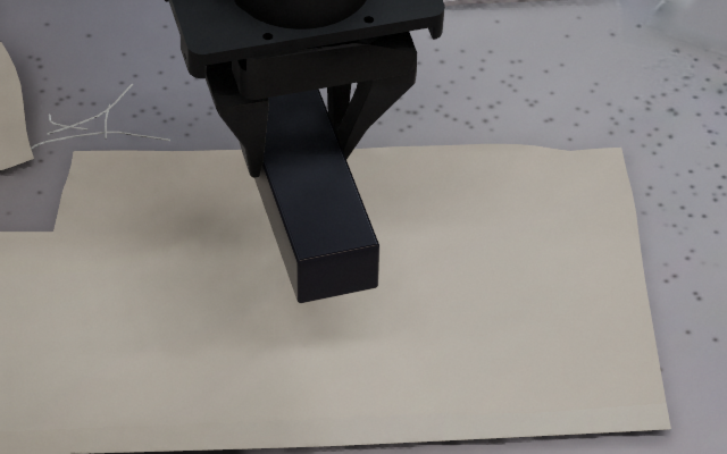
What distance is there between the point at <474, 167> and the black bar at <311, 241>? [cm] Digits only.
15.0
What distance is there between the cream sheet at <319, 434> and the point at <539, 308>? [cm] Digits only.
11.8
What distance is there between the point at <663, 124> and the point at <69, 302>? [cm] Digits only.
29.3
